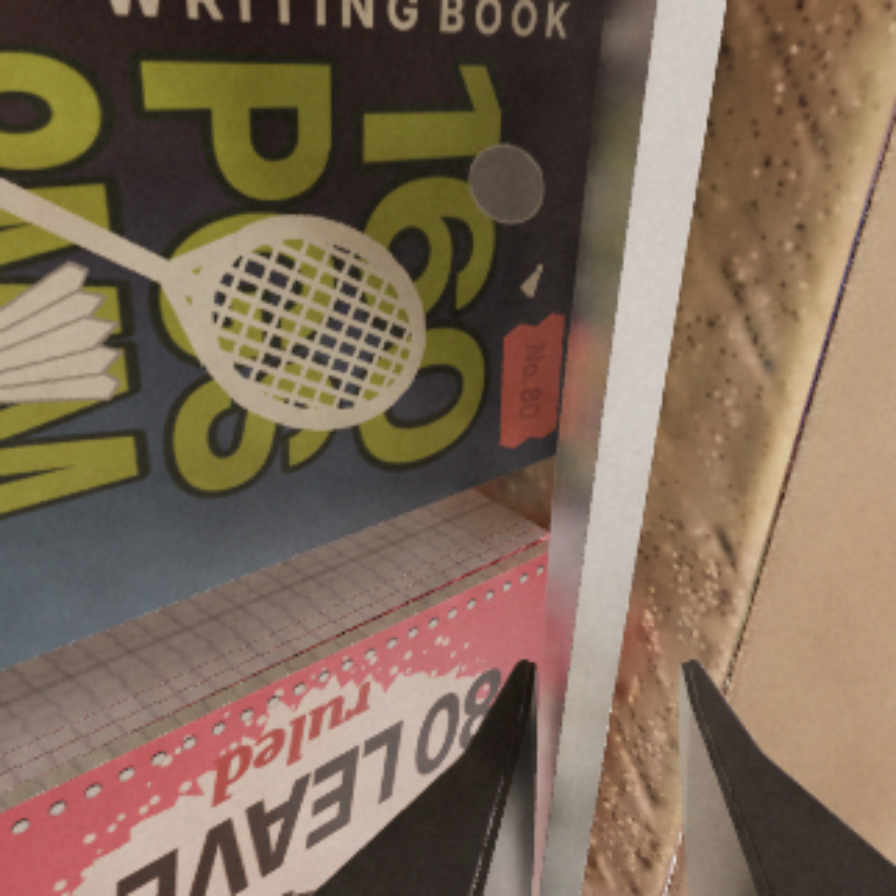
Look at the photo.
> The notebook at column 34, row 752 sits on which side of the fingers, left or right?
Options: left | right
left
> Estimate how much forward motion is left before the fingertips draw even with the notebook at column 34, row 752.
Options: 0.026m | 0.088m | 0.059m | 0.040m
0.059m
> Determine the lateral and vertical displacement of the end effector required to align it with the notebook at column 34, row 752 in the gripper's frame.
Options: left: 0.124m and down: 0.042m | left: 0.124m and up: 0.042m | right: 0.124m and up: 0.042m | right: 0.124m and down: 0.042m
left: 0.124m and down: 0.042m
